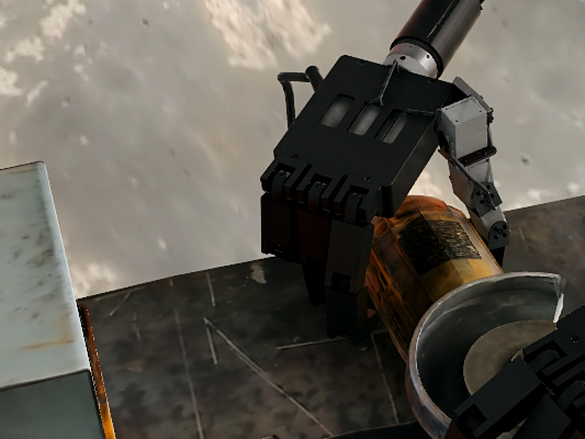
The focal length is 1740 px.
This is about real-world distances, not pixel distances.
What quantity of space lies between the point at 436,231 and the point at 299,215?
0.12 meters

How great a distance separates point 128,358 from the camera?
4.955ft

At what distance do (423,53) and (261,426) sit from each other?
0.34 m

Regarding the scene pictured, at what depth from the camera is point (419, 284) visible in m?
1.41

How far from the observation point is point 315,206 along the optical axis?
139.3 centimetres

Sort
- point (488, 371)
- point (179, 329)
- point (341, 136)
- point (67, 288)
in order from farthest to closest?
point (179, 329)
point (341, 136)
point (488, 371)
point (67, 288)

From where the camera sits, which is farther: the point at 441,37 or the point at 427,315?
the point at 441,37

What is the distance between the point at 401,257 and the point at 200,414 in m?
0.21

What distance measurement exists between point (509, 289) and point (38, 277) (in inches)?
15.31

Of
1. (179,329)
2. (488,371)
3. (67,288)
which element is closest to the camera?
(67,288)

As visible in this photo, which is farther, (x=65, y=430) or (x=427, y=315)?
(x=427, y=315)

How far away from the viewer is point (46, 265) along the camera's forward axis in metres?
1.19

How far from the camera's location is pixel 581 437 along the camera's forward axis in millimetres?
1151

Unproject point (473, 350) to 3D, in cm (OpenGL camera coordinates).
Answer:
(13.6, -9.8, -130.8)

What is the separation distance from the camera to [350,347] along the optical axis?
1.50 metres

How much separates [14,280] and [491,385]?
332 millimetres

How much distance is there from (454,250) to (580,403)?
0.29m

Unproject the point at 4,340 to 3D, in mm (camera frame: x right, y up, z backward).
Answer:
(-189, -80, -1146)

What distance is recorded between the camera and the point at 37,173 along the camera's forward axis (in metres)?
1.26

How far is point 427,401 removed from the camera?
125.2 centimetres

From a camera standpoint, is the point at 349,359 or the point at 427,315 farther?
the point at 349,359

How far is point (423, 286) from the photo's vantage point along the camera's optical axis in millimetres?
1407

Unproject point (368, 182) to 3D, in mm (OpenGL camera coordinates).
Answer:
(60, 29, -1386)
